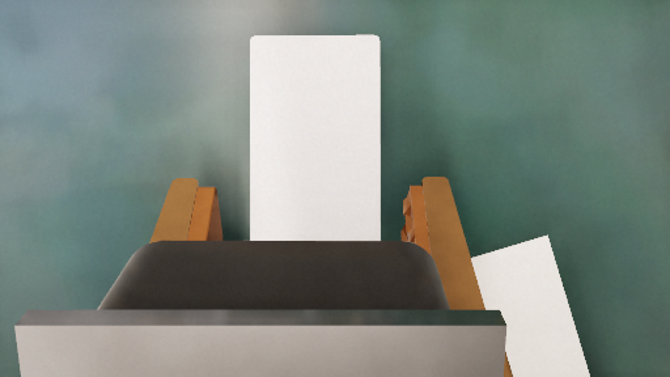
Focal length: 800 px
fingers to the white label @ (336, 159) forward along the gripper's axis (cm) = 1.5
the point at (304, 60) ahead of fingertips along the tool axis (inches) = 1.1
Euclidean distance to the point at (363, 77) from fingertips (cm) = 2.8
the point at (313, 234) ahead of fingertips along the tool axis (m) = 0.006
